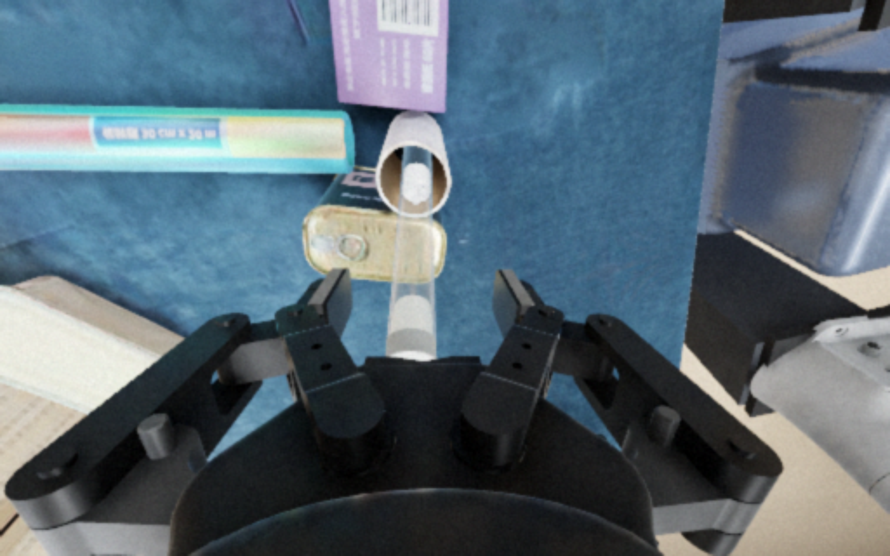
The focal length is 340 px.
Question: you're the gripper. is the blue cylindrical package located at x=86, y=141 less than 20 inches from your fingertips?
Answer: Yes.

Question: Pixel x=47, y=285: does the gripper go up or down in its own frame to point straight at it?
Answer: In the gripper frame, pointing straight at pixel x=47, y=285 requires the gripper to move down.

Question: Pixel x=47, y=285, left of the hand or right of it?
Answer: From the hand's current position, pixel x=47, y=285 is to the left.

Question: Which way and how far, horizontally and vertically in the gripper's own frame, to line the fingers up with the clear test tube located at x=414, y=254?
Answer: To center the clear test tube located at x=414, y=254 on the tool axis, the gripper moves 0.2 inches to the left and 0.5 inches up.

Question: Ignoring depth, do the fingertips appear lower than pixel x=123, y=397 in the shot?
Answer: No.

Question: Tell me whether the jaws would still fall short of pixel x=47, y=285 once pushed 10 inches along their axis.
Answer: No.

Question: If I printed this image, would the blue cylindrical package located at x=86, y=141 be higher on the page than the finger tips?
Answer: Yes.

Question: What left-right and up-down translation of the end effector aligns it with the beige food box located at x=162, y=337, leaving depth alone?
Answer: Relative to where the gripper currently aims, the beige food box located at x=162, y=337 lies 11.2 inches to the left and 5.4 inches down.

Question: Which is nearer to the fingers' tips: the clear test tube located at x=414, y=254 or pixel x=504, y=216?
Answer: Of the clear test tube located at x=414, y=254 and pixel x=504, y=216, the manipulator's fingertips sit nearer to the clear test tube located at x=414, y=254.

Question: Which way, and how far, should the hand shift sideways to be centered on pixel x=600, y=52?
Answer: The horizontal offset in the image from the tool tip to pixel x=600, y=52 is 5.3 inches to the right.

